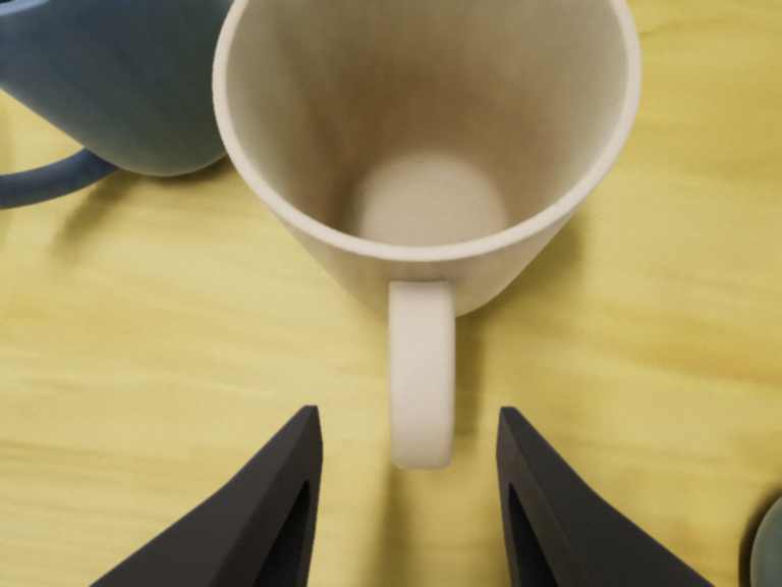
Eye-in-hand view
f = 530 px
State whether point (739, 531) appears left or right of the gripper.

Right.

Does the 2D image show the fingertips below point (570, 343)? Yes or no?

Yes.

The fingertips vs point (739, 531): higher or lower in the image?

Higher.

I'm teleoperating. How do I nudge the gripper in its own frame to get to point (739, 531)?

4.3 inches right, 2.9 inches down, 1.2 inches forward.

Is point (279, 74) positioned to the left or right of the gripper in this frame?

Left.

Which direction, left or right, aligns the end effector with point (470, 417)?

Right.

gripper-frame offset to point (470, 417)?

0.9 inches right, 2.0 inches down, 2.3 inches forward.

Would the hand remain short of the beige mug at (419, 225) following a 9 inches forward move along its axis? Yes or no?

No.

